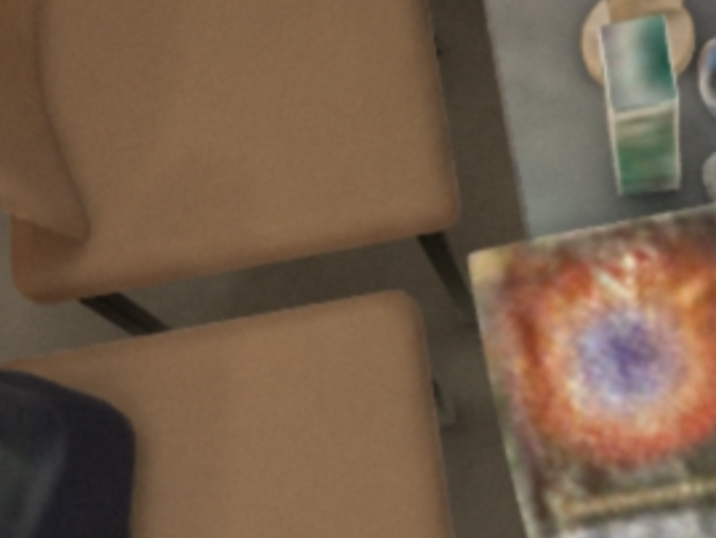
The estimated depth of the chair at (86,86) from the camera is 1.2 m.
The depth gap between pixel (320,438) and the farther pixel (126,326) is 0.3 m.
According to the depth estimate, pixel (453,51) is 1.7 m from the camera.
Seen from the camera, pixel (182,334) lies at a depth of 1.1 m.
